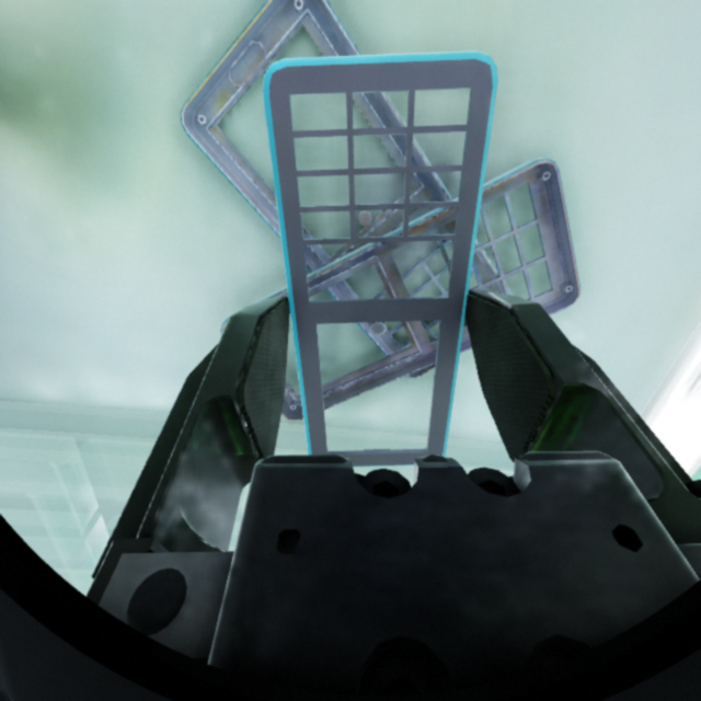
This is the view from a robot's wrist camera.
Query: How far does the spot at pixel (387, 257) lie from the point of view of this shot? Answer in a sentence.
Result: The range from the camera to the spot at pixel (387, 257) is 125 millimetres.
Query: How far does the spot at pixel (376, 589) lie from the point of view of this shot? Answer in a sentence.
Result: The range from the camera to the spot at pixel (376, 589) is 24 millimetres.
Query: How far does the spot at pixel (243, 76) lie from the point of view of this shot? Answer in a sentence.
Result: The range from the camera to the spot at pixel (243, 76) is 106 millimetres.
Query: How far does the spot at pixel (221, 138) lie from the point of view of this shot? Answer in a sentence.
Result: The range from the camera to the spot at pixel (221, 138) is 113 millimetres.
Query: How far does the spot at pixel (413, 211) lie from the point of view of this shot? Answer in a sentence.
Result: The range from the camera to the spot at pixel (413, 211) is 125 millimetres.
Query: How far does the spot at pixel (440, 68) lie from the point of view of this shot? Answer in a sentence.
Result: The range from the camera to the spot at pixel (440, 68) is 76 millimetres.
